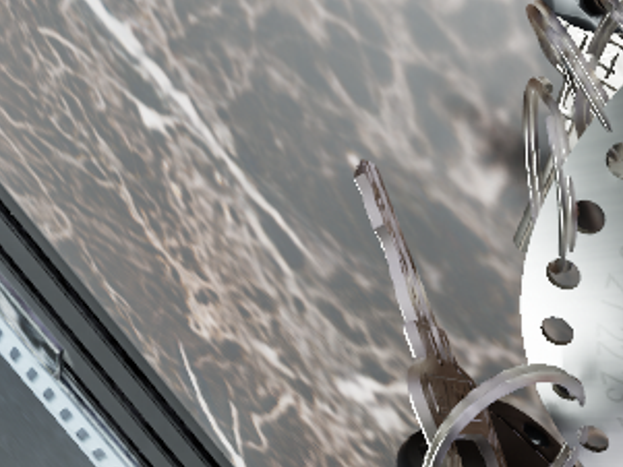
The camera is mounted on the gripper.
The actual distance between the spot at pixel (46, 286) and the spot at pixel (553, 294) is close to 242 mm.
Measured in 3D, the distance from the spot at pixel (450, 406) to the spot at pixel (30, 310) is 255 mm.
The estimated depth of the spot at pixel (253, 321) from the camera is 209 mm.
